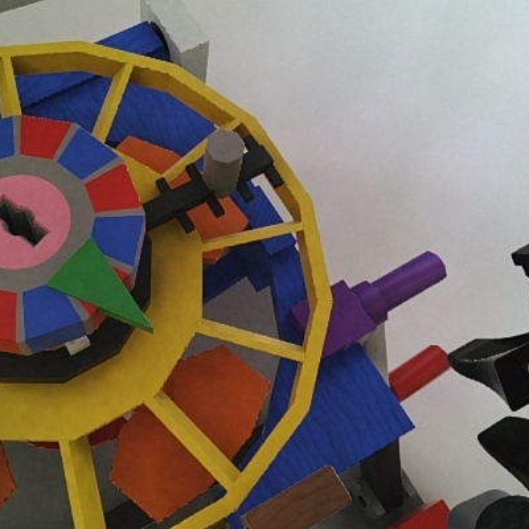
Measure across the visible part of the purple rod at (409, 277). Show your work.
Real span ~ 1.6 cm
Edges: (402, 264), (419, 293)
Span in the image = sqrt((419 - 402)**2 + (293 - 264)**2) = 34 px
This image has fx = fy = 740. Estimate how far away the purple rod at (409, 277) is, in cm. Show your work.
Depth = focal length * real span / span in the image = 740 * 1.6 / 34 = 34.8 cm
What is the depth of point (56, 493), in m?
0.47
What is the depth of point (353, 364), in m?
0.34
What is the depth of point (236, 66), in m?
0.61
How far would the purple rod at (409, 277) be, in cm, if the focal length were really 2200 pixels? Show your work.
Depth = focal length * real span / span in the image = 2200 * 1.6 / 34 = 103.5 cm
